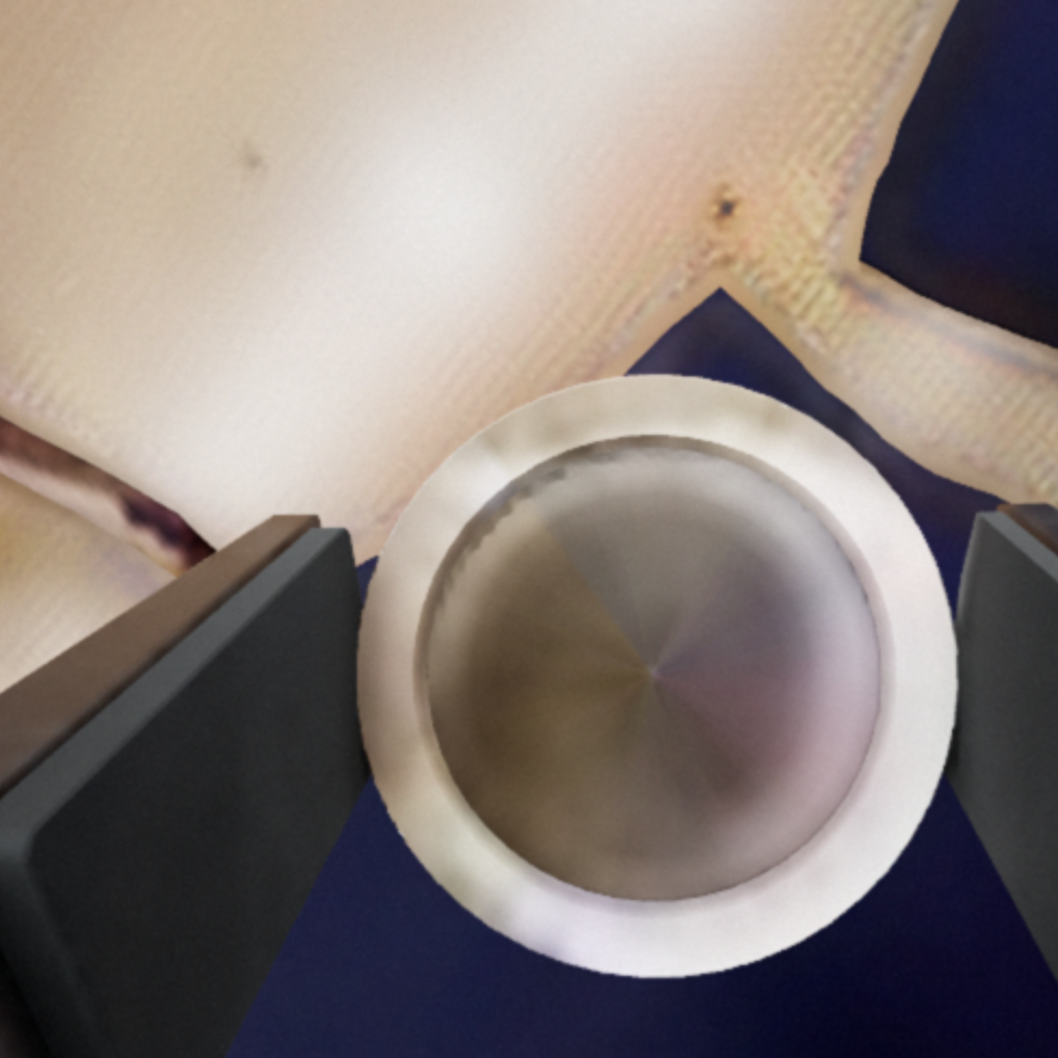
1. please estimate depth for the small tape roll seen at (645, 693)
It's 7.3 cm away.
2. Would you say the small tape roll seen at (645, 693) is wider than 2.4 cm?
Yes
